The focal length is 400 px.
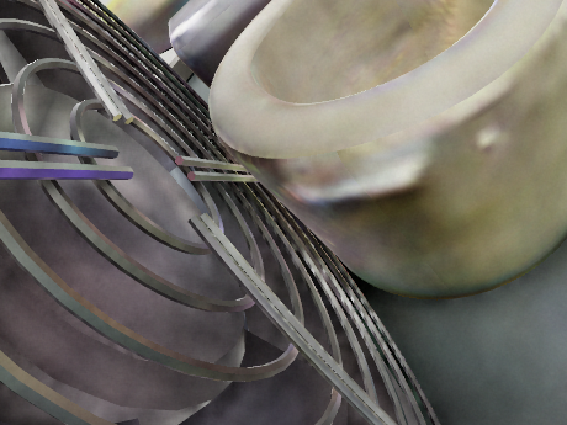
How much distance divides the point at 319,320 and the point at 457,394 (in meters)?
0.046

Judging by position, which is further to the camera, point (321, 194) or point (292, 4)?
point (292, 4)

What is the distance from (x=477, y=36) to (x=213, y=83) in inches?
2.81

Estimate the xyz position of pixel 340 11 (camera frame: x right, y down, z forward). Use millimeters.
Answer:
(17, -66, 120)

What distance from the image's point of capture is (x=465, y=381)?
0.295 ft

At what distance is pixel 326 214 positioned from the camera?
79mm

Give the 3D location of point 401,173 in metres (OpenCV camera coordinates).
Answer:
(0.018, -0.006, 0.059)

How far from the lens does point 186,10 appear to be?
0.471ft

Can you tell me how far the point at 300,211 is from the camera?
0.087m

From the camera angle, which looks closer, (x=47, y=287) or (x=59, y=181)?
(x=47, y=287)

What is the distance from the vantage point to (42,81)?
10.6 cm

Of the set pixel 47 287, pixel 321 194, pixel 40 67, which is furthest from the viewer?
pixel 321 194

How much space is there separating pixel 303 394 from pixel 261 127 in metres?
0.059

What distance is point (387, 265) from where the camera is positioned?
3.68 inches

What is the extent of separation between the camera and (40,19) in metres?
0.091

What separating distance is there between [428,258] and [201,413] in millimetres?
57

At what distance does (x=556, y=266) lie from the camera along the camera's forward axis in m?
0.089
